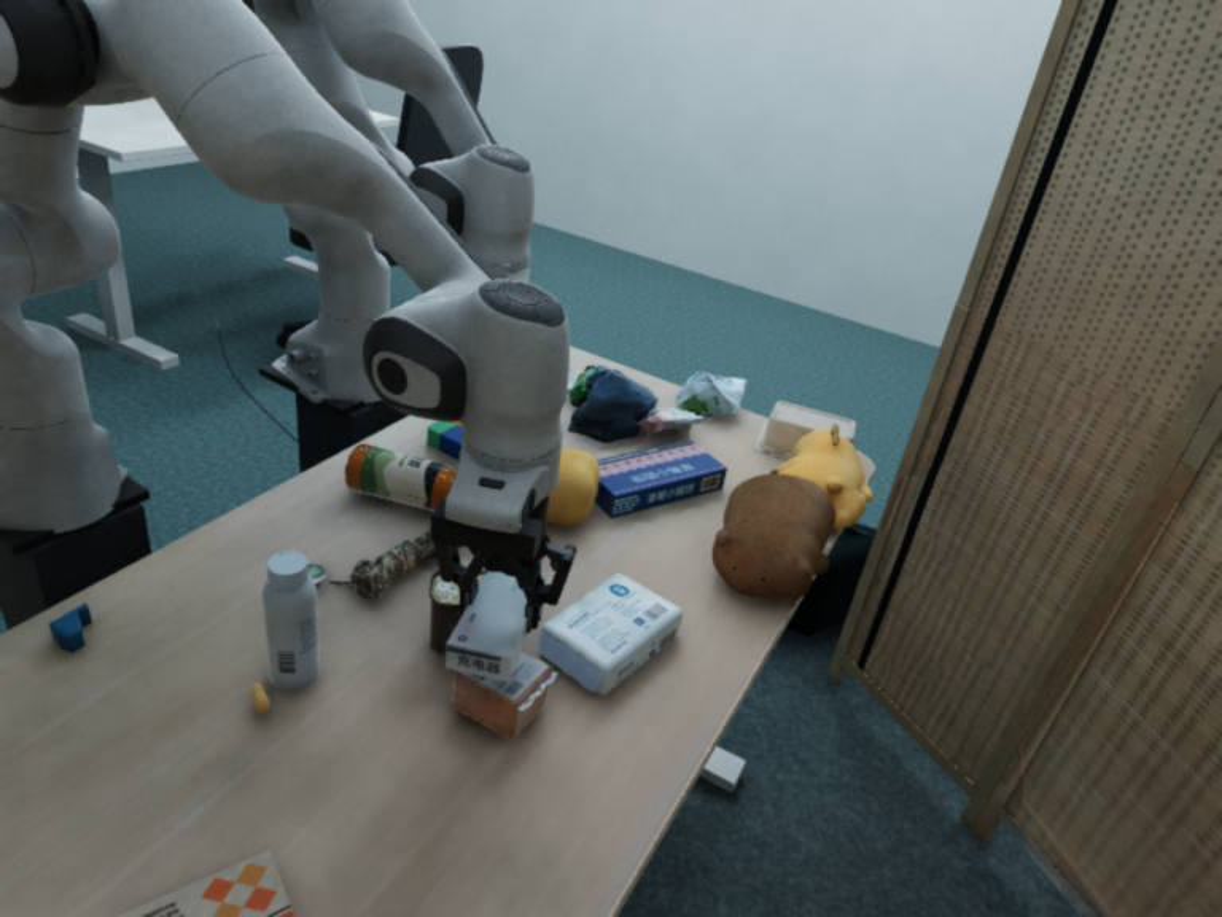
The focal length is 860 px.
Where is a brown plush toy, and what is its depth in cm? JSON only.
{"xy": [770, 527], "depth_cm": 112.4}
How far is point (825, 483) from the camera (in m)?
1.30
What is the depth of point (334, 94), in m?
1.22
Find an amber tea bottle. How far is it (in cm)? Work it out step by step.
Position in the image: (412, 483)
Edges: (393, 500), (404, 453)
Size in the image = sqrt((404 - 393)**2 + (500 - 453)**2) = 48 px
Physical size ~ 6.7 cm
Distance = focal length * physical size / size in the image = 860 * 6.7 / 48 = 120.0 cm
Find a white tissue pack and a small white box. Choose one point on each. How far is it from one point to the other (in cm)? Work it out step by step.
White tissue pack: at (634, 616), depth ~ 100.7 cm
Small white box: at (500, 637), depth ~ 81.4 cm
Offset in the image plane ~ 13.3 cm
Depth offset = 100.7 - 81.4 = 19.3 cm
Total distance = sqrt(offset in the image plane**2 + depth offset**2) = sqrt(13.3**2 + 19.3**2) = 23.4 cm
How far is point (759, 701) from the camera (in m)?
2.00
